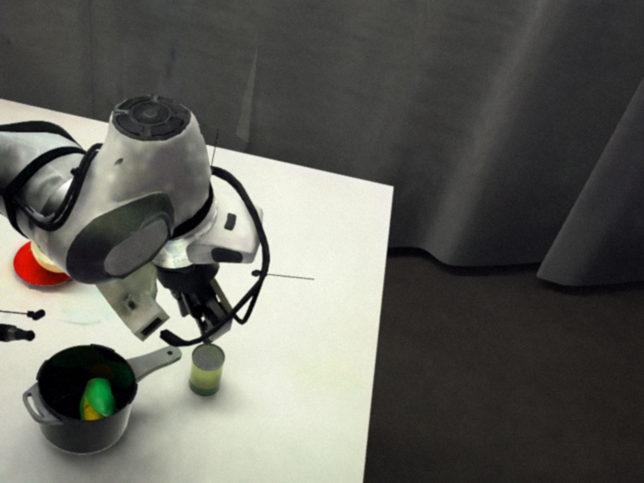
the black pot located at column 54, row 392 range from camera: 1.09 metres
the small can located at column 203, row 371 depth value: 1.10 metres
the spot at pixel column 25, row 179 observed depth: 0.76 metres
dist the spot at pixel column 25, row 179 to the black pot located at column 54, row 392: 0.42 metres
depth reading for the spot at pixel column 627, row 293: 2.54 metres
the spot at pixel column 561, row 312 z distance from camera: 2.44 metres
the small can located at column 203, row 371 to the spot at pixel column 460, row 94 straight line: 1.19 metres
